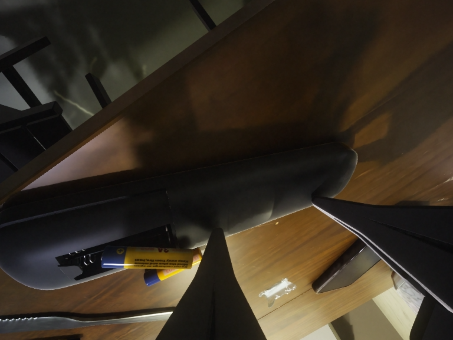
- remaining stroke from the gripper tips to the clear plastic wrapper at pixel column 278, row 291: 0.052 m
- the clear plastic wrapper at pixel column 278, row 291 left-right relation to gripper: Right
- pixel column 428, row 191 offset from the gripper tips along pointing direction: 0.111 m
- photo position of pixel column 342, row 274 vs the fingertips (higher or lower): Lower
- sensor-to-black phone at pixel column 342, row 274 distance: 0.316 m
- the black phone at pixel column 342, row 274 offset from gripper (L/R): Right by 0.161 m
